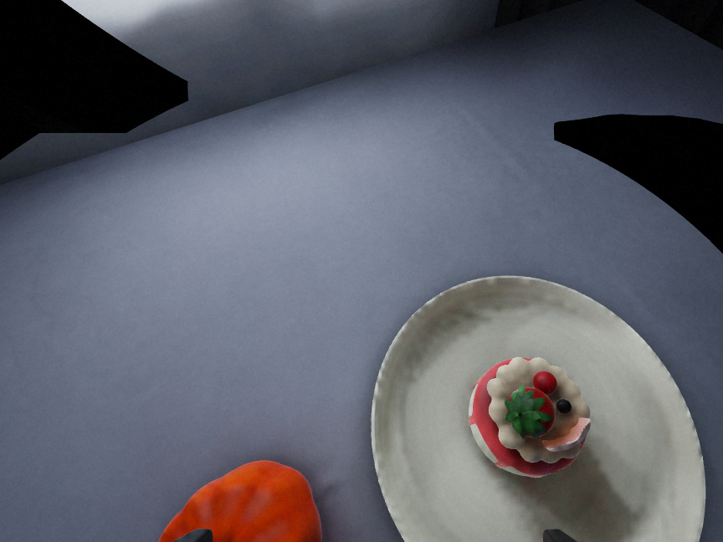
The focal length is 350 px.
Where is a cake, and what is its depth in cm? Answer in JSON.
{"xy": [514, 410], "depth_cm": 18.0}
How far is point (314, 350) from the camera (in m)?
0.266
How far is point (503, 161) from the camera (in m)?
0.369
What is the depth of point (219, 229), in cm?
32.7
